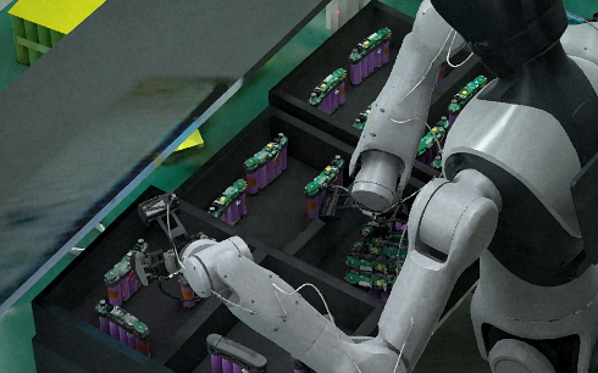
depth at the point at (x=132, y=362) (feet): 13
depth at the point at (x=269, y=182) (feet): 15
depth at the point at (x=212, y=255) (feet): 12
depth at the point at (x=410, y=157) (feet): 13
depth at the point at (x=404, y=127) (feet): 13
depth at the point at (x=311, y=220) (feet): 15
the point at (x=284, y=238) observed depth (feet): 15
